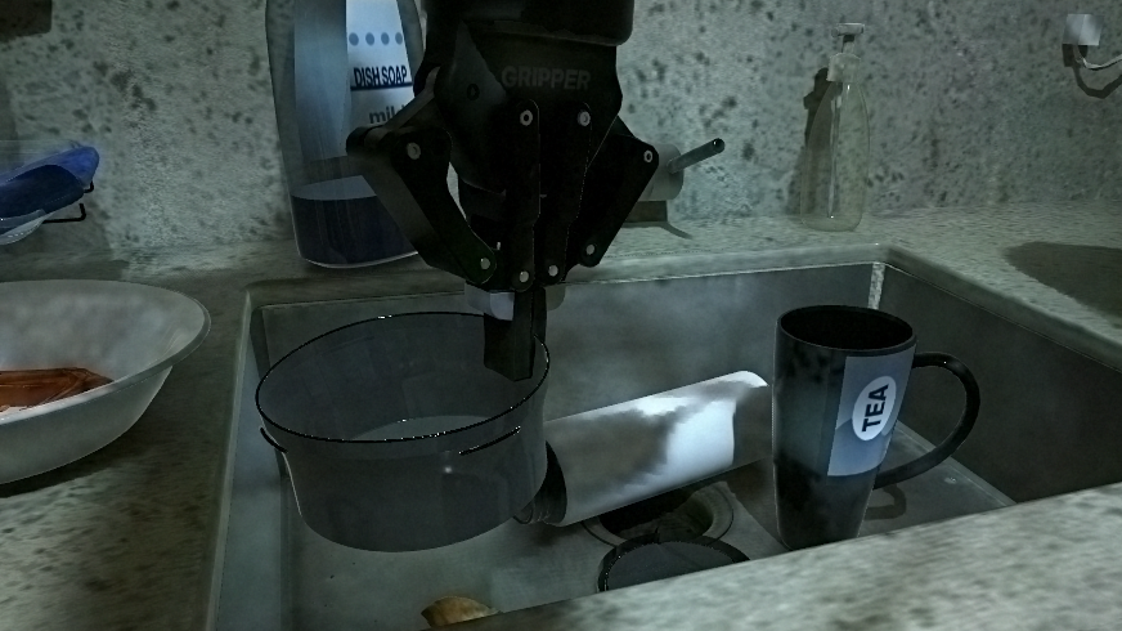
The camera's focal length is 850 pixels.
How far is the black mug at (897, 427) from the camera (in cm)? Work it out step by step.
Physical span ≈ 12.7 cm
Opposite edges: (772, 427), (972, 427)
Span in pixels = 972 - 772 = 200 px
Depth = focal length · physical span / span in pixels = 850 · 12.7 / 200 = 54.0 cm
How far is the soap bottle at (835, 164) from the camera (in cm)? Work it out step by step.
Physical span ≈ 12.9 cm
Opposite edges: (830, 231), (843, 82)
Span in pixels = √((843 - 830)² + (231 - 82)²) = 150 px
Depth = focal length · physical span / span in pixels = 850 · 12.9 / 150 = 73.1 cm
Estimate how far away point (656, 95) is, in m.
0.755
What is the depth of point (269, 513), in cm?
52.7
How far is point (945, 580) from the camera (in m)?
0.309
